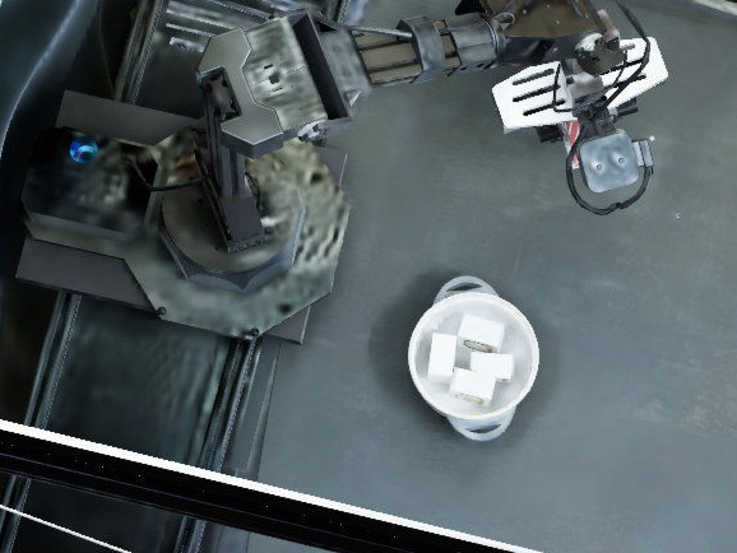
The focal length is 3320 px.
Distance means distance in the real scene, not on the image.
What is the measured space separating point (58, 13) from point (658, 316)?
62.4 cm

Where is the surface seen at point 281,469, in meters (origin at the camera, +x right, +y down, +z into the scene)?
(-0.080, 0.177, 3.046)

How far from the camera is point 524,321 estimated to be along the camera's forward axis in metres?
3.019

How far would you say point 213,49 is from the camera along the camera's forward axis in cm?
263.6

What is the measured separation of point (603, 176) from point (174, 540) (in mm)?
526

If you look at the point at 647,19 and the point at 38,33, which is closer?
the point at 38,33

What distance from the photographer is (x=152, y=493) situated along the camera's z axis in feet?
5.701

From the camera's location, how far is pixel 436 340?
303.0cm

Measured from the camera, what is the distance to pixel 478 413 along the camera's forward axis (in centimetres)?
305.2

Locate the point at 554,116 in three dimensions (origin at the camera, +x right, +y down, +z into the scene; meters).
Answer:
(0.163, -0.141, 2.923)

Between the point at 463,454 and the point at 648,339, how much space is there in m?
0.202

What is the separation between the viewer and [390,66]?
2.704 metres

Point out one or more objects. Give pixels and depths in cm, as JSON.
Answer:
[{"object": "white rectangular block", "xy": [460, 385], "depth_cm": 302.1}]

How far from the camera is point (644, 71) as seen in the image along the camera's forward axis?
9.616 ft

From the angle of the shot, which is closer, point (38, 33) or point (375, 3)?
point (38, 33)

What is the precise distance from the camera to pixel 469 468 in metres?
3.044

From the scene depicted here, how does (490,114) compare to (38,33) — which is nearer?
(38,33)

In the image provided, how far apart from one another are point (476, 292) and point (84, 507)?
40.9 centimetres
